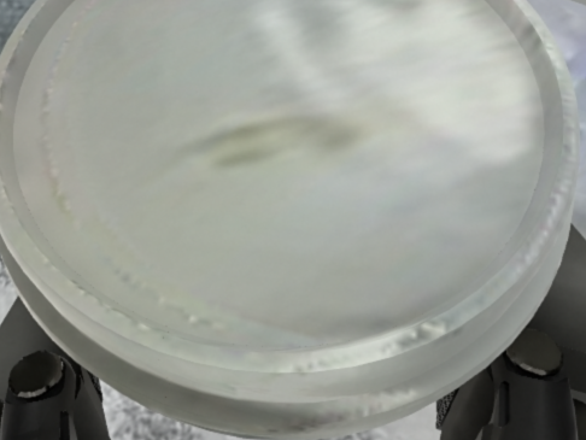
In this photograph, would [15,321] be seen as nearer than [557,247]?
No

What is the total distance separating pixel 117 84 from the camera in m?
0.070

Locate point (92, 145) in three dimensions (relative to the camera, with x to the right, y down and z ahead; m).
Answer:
(-0.026, -0.010, 0.065)

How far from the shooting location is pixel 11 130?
0.215 feet

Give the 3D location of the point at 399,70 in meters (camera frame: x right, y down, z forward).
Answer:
(0.015, -0.021, 0.070)

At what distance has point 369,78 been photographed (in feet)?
0.228

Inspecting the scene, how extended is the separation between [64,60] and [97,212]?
0.028 meters

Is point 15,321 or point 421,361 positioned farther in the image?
point 15,321

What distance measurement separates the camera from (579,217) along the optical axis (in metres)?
0.213

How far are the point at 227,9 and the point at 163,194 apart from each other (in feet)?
0.112

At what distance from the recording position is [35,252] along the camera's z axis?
54mm

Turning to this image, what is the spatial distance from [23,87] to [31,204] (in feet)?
0.067

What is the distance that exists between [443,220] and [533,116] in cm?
2.1

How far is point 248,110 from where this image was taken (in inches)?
2.62

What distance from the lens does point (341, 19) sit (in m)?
0.075

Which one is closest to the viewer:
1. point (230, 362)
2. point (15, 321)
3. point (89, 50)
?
point (230, 362)

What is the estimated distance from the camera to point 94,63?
0.072 meters

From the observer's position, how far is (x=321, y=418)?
0.180ft

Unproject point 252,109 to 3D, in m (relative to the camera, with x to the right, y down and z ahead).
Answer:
(-0.005, -0.015, 0.067)

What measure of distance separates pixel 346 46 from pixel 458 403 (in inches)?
2.70

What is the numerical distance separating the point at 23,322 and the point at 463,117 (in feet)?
0.278

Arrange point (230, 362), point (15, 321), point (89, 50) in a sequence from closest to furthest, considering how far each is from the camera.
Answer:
1. point (230, 362)
2. point (89, 50)
3. point (15, 321)

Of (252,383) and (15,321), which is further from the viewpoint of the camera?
(15,321)
